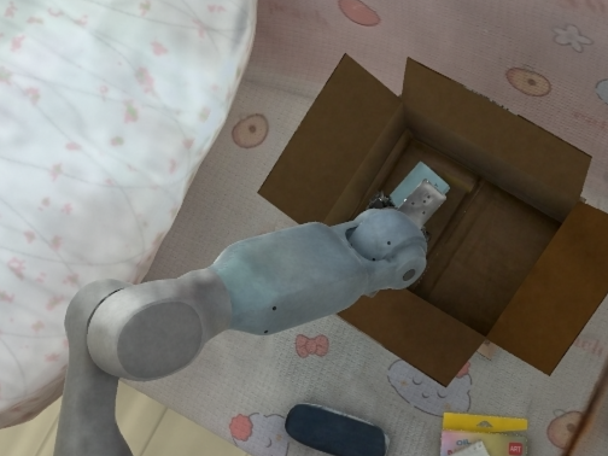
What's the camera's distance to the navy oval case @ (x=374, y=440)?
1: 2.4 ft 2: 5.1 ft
2
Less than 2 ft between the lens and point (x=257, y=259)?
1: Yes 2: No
2
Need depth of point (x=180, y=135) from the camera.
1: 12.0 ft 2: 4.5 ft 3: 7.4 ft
2
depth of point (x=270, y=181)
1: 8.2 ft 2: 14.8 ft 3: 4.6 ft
3
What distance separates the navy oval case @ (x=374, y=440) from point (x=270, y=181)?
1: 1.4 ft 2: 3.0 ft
1
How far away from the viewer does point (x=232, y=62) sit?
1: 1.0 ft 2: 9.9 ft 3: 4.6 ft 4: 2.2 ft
3
